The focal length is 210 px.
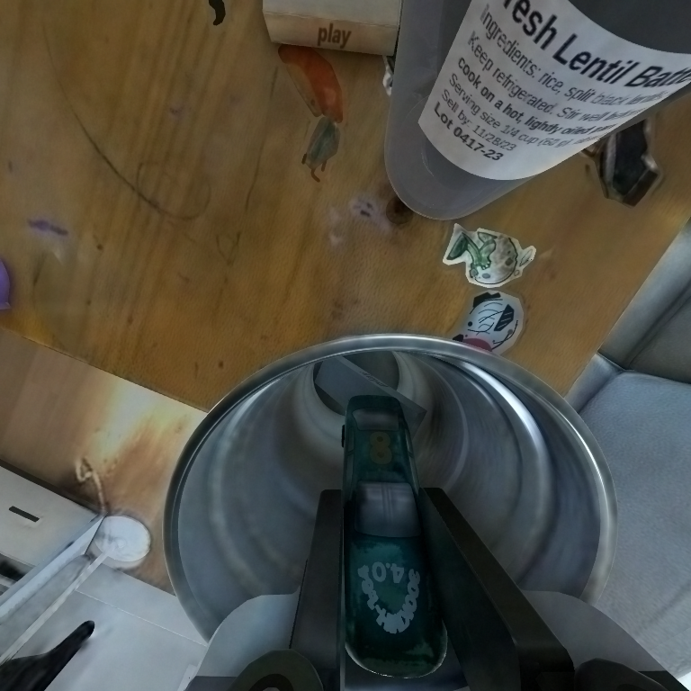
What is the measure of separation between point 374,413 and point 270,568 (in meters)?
0.059

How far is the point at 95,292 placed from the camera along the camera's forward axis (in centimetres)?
15.5

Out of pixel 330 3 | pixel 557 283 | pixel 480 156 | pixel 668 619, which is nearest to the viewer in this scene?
pixel 480 156

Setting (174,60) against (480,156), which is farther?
(174,60)

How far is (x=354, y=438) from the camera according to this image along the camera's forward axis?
7.5 centimetres

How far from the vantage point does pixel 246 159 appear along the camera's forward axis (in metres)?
0.140

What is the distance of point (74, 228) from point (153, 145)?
0.266ft

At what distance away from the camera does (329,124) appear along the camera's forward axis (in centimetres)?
13.7

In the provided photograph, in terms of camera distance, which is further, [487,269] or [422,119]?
[487,269]

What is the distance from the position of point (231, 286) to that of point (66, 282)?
121 mm

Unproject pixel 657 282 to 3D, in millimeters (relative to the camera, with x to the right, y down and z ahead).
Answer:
(1000, -203, 673)

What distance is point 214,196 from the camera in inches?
5.68

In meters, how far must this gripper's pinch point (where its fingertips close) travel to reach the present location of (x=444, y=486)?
0.042

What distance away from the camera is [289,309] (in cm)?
15.8

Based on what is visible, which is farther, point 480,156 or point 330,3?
point 330,3

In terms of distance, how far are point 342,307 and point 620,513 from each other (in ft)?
3.177

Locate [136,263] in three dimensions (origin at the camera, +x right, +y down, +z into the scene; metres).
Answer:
(-0.151, -0.059, 0.152)

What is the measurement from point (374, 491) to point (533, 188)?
0.210m

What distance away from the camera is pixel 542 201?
146 mm

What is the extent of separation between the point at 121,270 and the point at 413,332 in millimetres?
219

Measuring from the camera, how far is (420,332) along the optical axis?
0.162 meters

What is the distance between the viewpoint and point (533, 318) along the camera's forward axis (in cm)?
16.0

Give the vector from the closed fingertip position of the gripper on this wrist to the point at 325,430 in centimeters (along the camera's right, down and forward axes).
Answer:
(-2.5, 0.4, 7.8)

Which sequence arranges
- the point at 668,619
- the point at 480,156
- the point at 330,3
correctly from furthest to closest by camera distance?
the point at 668,619 → the point at 330,3 → the point at 480,156

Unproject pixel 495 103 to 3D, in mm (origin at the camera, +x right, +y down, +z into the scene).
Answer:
(44, -72, 62)

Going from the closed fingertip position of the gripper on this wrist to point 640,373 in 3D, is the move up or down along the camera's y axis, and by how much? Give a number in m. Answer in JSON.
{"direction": "down", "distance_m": 0.039}

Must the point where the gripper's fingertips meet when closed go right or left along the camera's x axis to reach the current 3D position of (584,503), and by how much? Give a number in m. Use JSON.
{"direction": "right", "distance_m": 0.042}
